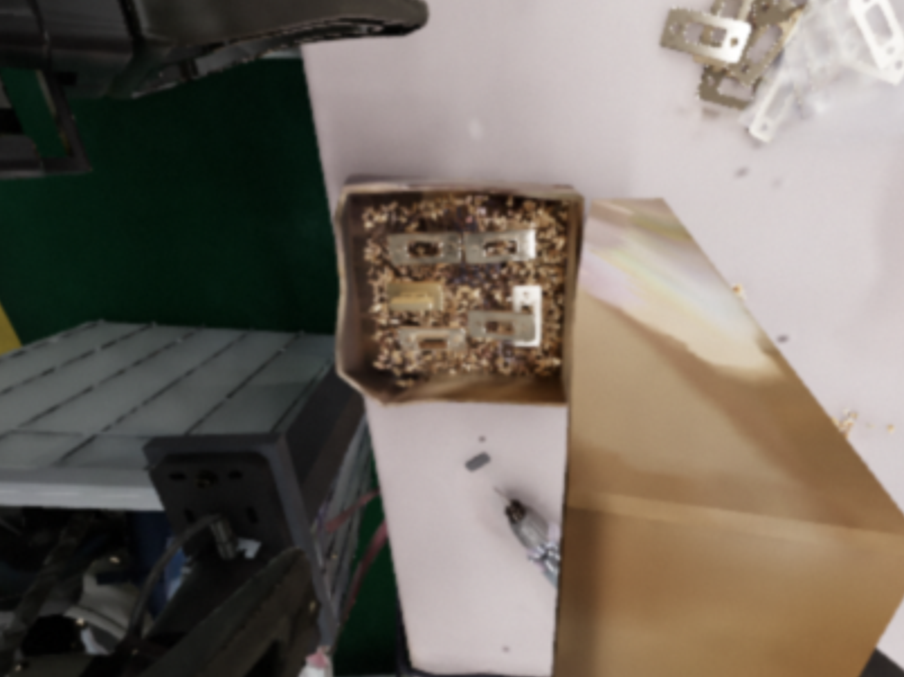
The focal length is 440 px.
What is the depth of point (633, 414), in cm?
5.5
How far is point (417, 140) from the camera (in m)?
0.224
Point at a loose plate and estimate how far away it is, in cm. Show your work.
Pixel: (448, 253)
Endpoints: (389, 248), (460, 248)
Apparent span = 460 - 389 = 71 px
Real span ~ 3.8 cm
Depth = focal length * real span / apparent span = 440 * 3.8 / 71 = 23.5 cm
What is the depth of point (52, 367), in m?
0.818
